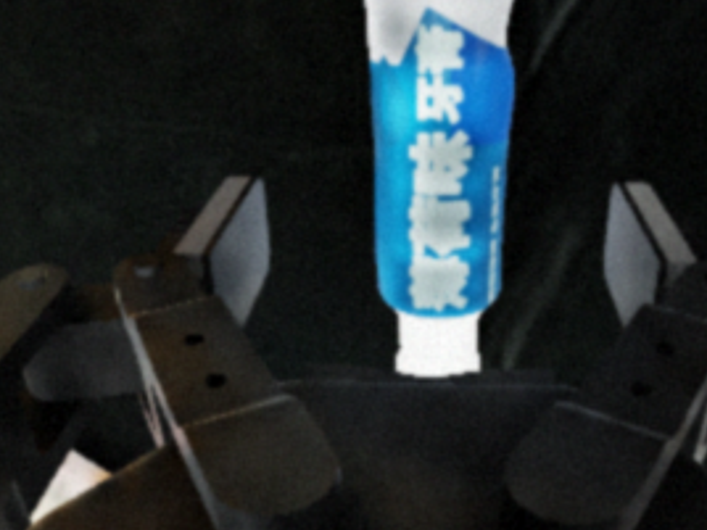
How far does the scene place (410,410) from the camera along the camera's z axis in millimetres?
85

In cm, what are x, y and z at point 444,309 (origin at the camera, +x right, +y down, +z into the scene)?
(2.5, 1.3, 20.7)

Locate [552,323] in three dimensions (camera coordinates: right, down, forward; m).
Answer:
(0.068, 0.021, 0.251)

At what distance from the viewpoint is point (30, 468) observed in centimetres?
10.0

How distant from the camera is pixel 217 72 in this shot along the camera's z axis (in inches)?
8.44

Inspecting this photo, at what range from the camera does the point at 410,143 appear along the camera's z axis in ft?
0.62

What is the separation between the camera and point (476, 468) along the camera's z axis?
0.08 metres

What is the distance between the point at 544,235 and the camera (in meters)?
0.23

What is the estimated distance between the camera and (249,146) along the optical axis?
227 millimetres

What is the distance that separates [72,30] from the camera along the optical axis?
0.21m

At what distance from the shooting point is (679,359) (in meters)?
0.08
